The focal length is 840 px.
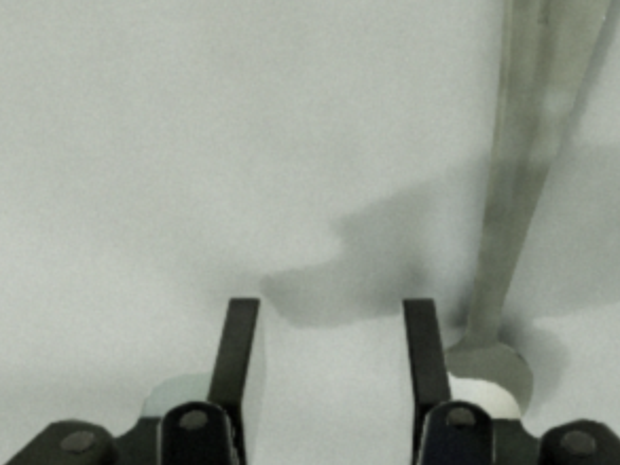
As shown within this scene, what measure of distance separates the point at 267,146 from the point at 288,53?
0.069 ft

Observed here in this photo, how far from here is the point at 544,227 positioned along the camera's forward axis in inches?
6.62

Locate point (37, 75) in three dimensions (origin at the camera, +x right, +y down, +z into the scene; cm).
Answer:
(-4.5, -2.6, 14.2)

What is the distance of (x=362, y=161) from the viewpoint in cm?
15.5

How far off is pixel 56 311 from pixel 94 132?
0.06 meters

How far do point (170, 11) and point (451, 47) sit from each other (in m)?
0.04

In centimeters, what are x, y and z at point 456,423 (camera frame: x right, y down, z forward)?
(2.4, 3.2, 13.7)

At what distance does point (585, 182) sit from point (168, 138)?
0.08 meters

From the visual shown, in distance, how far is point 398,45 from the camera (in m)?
0.14

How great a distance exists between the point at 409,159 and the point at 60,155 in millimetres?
64

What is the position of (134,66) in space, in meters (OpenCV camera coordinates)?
(-0.028, -0.027, 0.140)

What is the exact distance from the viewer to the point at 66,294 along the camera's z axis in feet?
0.62

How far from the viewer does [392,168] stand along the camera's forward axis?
15.6cm

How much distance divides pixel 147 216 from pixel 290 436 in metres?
0.10

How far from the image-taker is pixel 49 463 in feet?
0.44

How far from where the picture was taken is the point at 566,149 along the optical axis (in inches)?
5.96

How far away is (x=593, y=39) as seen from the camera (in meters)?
0.13

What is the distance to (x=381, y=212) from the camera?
16.6cm
